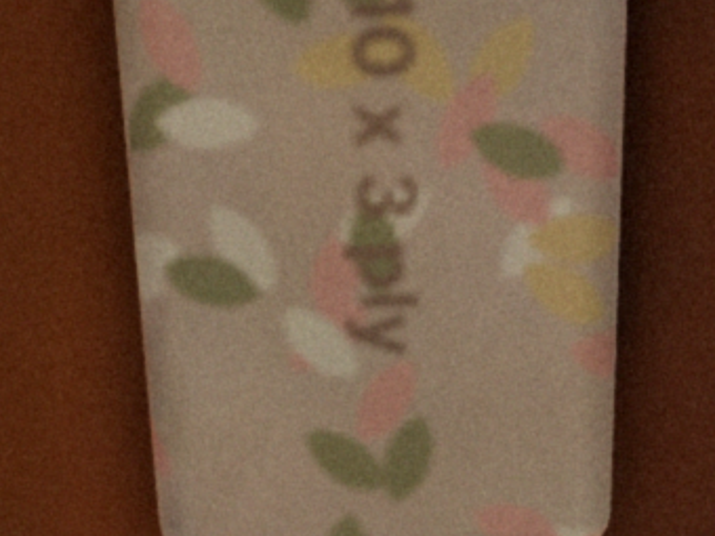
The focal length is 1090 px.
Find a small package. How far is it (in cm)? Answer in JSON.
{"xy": [333, 339], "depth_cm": 13.5}
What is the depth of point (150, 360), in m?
0.138
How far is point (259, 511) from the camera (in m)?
0.141
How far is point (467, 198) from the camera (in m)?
0.130
